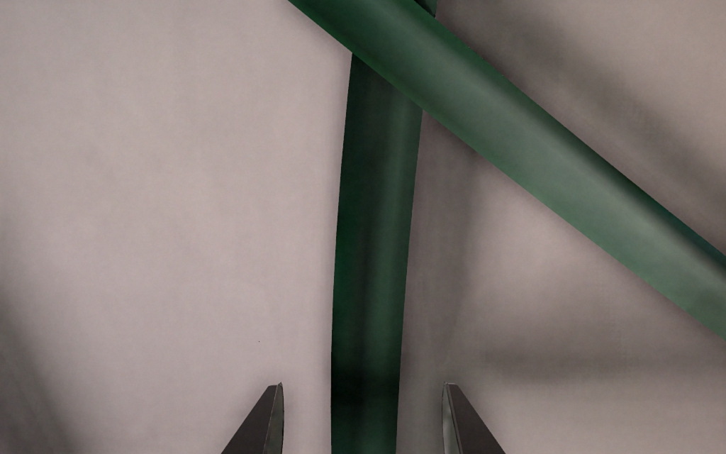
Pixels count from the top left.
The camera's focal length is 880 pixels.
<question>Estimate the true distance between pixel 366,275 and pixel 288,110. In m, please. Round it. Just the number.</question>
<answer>0.02</answer>
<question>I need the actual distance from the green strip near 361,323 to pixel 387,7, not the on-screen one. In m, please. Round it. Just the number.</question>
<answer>0.04</answer>
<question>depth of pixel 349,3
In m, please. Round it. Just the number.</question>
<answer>0.08</answer>
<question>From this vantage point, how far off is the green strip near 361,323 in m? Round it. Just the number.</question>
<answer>0.10</answer>
